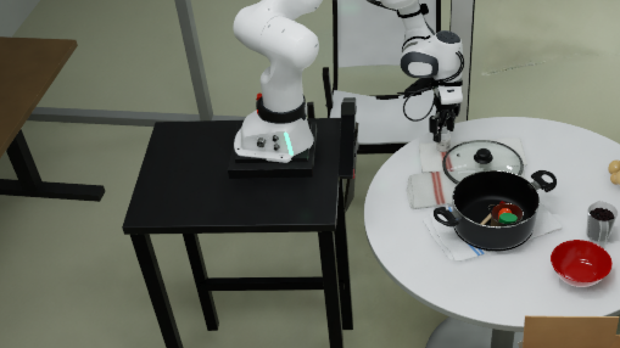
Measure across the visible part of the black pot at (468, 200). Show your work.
Actual size ≈ 31.2 cm
Edges: (433, 211), (538, 211)
Apparent size = 538 - 433 = 105 px
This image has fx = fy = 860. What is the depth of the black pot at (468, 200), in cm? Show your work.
Distance from the camera = focal length × actual size / apparent size = 860 × 31.2 / 105 = 255.5 cm
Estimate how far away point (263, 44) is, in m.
2.16
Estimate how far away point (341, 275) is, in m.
3.00
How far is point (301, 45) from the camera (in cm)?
211.4
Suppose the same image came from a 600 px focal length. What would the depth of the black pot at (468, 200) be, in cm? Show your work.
Distance from the camera = focal length × actual size / apparent size = 600 × 31.2 / 105 = 178.3 cm
